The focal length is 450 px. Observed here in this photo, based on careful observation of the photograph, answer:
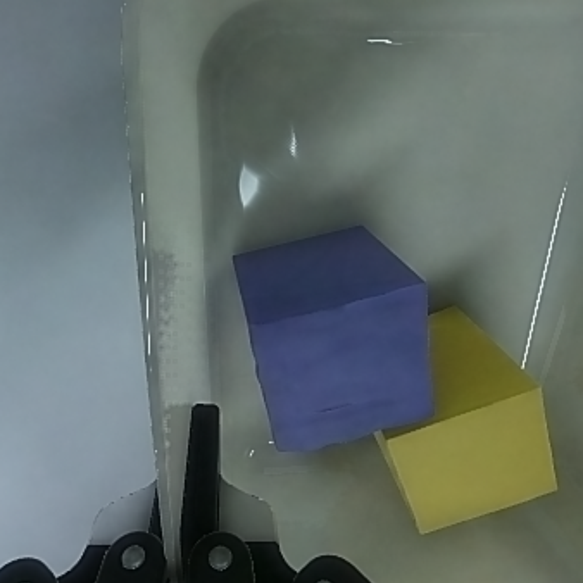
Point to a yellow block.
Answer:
[440,487]

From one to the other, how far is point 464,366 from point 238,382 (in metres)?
0.10

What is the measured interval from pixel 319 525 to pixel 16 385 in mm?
179

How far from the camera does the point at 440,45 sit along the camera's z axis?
17.5 cm

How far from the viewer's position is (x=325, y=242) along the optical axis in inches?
7.66

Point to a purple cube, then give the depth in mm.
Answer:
(323, 295), 157 mm

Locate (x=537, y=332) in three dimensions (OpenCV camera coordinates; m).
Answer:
(0.118, 0.016, 0.250)

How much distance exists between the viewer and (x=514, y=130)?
0.20 m

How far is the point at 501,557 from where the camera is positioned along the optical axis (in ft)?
0.76

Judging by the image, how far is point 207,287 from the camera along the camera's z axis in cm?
19.4

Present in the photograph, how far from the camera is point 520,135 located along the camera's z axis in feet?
0.66

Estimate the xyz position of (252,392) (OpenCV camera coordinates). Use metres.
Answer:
(-0.026, 0.050, 0.239)

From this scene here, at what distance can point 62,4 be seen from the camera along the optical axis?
0.16m

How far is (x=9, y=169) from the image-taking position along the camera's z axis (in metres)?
0.18

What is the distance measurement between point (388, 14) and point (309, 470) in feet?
0.72
